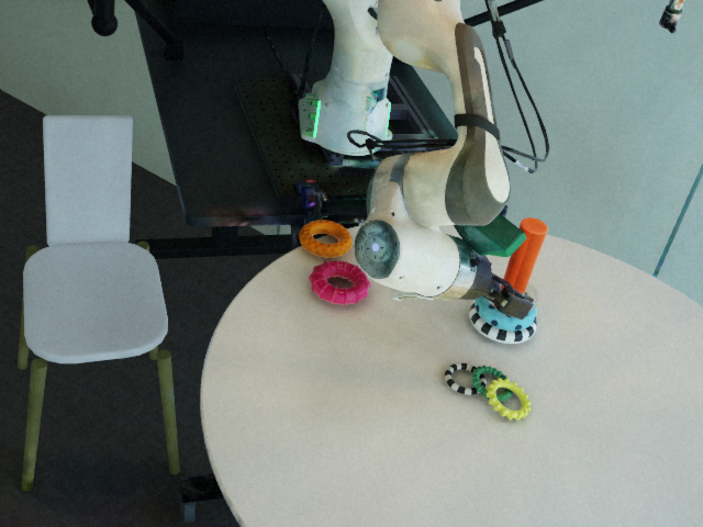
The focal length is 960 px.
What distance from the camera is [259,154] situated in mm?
1877

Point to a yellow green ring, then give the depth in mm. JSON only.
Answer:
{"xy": [499, 383], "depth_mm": 1360}

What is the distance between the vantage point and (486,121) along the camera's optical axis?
1175 millimetres

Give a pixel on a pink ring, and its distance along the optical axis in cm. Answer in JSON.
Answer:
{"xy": [327, 294], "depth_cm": 146.1}

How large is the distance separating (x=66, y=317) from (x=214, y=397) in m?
1.08

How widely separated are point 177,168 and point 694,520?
1072 millimetres

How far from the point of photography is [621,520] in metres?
1.23

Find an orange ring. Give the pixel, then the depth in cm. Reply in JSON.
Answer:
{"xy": [331, 227], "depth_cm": 160.4}

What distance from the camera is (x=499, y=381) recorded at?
136.2 cm

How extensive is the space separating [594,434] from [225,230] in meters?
1.82

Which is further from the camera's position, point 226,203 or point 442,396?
point 226,203

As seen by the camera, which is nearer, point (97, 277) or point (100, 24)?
point (100, 24)

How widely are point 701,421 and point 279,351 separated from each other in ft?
2.05

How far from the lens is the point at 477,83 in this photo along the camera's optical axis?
118.5 centimetres

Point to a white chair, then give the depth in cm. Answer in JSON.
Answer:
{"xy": [86, 155], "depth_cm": 232.4}

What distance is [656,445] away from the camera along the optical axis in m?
1.35

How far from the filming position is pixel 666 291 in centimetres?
164.9

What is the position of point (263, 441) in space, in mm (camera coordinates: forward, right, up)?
(1235, -114, -230)

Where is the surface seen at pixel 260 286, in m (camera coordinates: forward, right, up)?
(1.483, -0.140, -0.035)

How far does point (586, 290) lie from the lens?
63.51 inches
